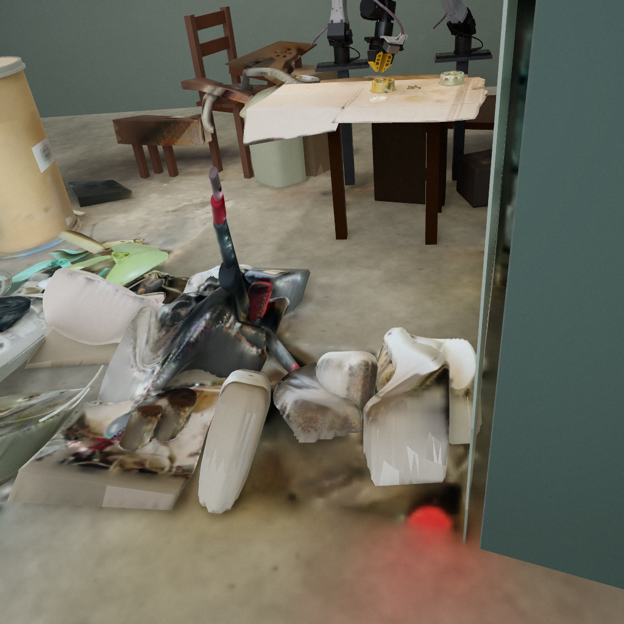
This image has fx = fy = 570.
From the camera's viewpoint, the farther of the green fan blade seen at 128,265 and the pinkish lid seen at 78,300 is the green fan blade.
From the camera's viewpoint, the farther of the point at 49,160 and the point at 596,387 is the point at 49,160.
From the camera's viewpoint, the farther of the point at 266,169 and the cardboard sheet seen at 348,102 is the point at 266,169.
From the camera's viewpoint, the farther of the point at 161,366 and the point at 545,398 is the point at 161,366.
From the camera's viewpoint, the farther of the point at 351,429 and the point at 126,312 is the point at 126,312.
